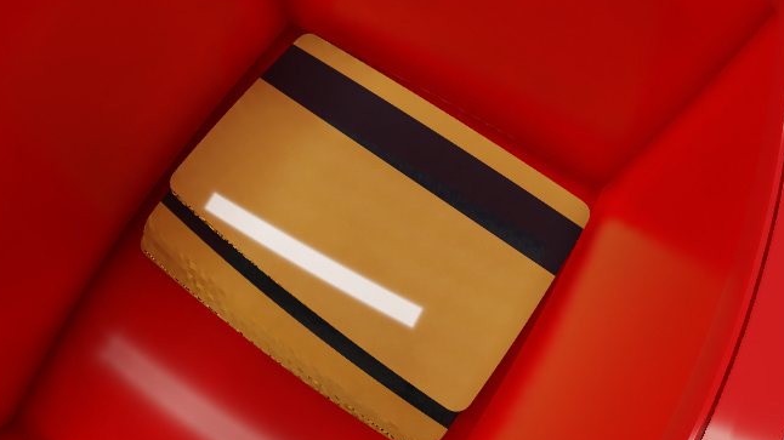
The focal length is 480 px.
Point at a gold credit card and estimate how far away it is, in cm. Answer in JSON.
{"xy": [438, 297], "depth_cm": 9.7}
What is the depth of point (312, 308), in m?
0.096
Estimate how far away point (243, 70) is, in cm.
12.6
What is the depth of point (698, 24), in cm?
6.0
